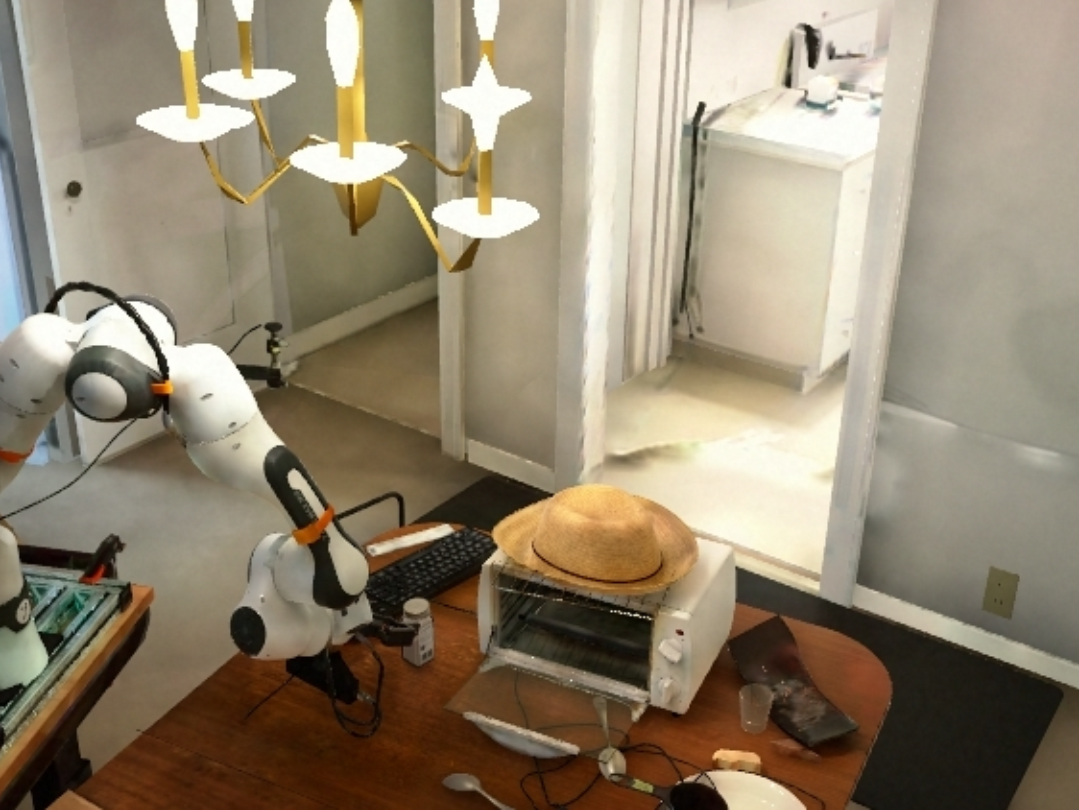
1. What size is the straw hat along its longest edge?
I'd guess 1.0 feet.
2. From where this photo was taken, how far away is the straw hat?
Approximately 6.7 feet.
